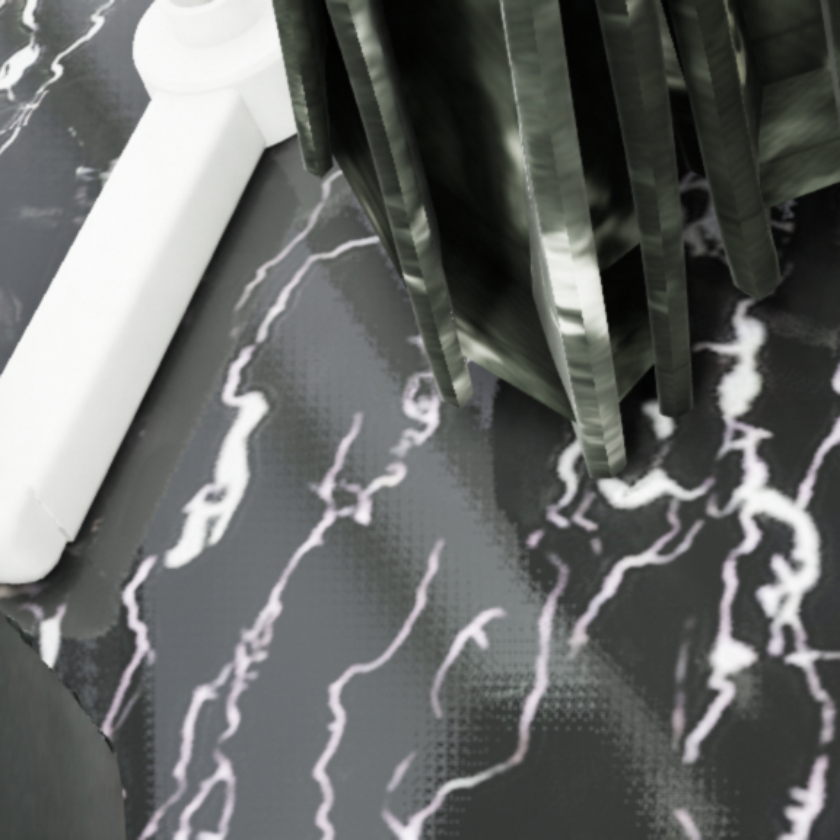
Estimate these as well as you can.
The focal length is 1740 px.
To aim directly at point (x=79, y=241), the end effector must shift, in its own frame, down.
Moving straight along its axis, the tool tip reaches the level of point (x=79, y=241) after 38.1 cm.
